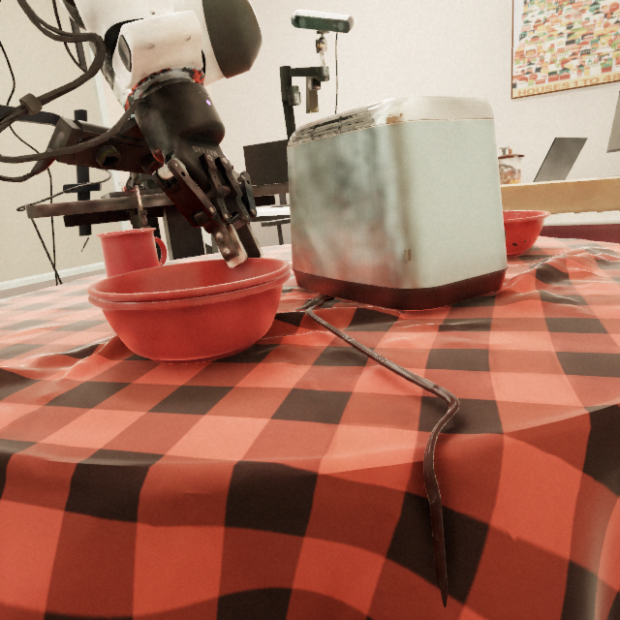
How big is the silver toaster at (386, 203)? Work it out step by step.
Actual size ≈ 22.8 cm
Edges: (289, 208), (501, 199)
Size in pixels = √((501 - 289)² + (208 - 199)²) = 212 px
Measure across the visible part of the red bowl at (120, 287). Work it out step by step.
Actual size ≈ 14.8 cm
Edges: (87, 293), (290, 267)
Size in pixels = √((290 - 87)² + (293 - 267)²) = 205 px
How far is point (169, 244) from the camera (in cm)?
113.8
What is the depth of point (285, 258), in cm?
87.5
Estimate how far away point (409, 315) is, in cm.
43.6
